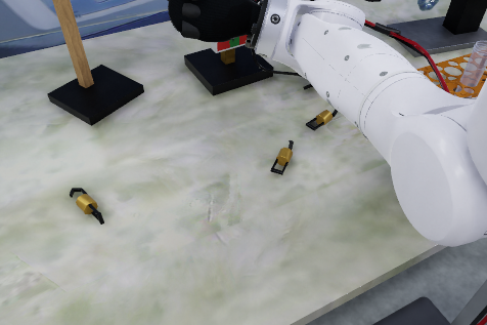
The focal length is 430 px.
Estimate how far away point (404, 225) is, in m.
0.583
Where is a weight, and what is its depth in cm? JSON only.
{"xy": [286, 157], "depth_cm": 64.2}
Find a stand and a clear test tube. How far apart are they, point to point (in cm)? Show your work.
Stand: at (114, 91), depth ≈ 74.5 cm
Clear test tube: at (476, 59), depth ≈ 68.2 cm
Offset in the image plane ≈ 59.9 cm
Depth offset = 74.5 - 68.2 = 6.3 cm
Straight-line distance = √(offset in the image plane² + depth offset²) = √(59.9² + 6.3²) = 60.2 cm
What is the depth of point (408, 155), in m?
0.324
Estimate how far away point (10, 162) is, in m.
0.645
